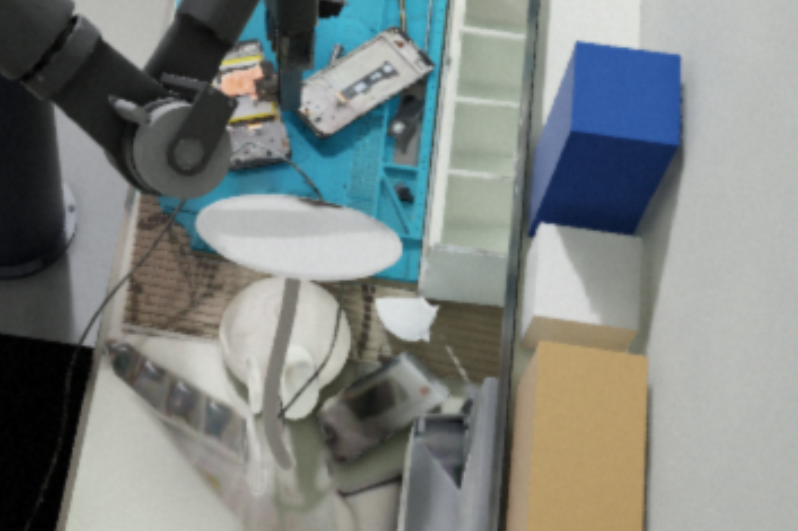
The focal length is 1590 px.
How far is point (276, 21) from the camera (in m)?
1.52
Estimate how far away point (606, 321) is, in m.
1.31
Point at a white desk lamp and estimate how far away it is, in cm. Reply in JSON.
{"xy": [337, 245], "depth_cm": 139.1}
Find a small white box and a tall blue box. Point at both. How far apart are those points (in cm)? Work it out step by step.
Small white box: at (570, 272), depth ≈ 133.2 cm
Tall blue box: at (604, 114), depth ≈ 127.3 cm
Gap in the image plane ≈ 12.6 cm
Depth gap = 133.2 − 127.3 = 5.9 cm
Distance = √(gap in the image plane² + depth gap²) = √(12.6² + 5.9²) = 13.9 cm
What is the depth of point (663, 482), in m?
1.18
